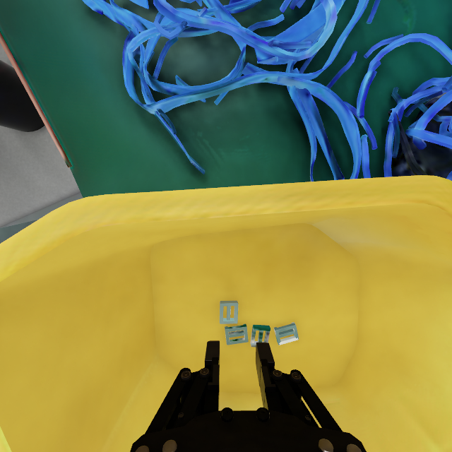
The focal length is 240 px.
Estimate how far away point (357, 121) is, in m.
0.21
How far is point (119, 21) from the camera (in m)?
0.18
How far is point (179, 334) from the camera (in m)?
0.22
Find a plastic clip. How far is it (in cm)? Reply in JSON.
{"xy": [231, 320], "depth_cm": 21.4}
